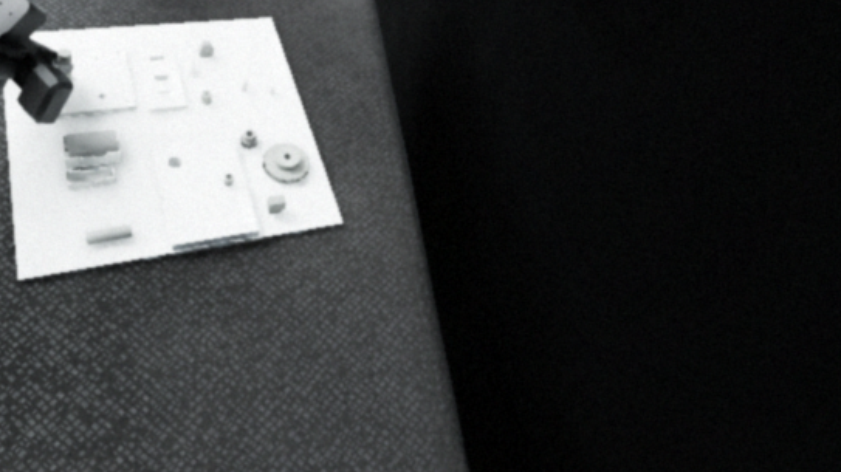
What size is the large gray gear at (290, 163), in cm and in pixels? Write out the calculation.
Physical size ≈ 6.1 cm
Endpoints: (263, 163), (309, 163)
Size in pixels = 309 - 263 = 46 px
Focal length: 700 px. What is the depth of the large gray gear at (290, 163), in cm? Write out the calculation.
Distance from the camera = focal length · physical size / size in pixels = 700 · 6.1 / 46 = 92.8 cm
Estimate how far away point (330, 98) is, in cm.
103.5
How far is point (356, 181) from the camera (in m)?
0.96
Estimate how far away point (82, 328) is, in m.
0.77
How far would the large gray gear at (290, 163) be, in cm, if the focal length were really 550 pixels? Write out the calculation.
Distance from the camera = focal length · physical size / size in pixels = 550 · 6.1 / 46 = 72.9 cm
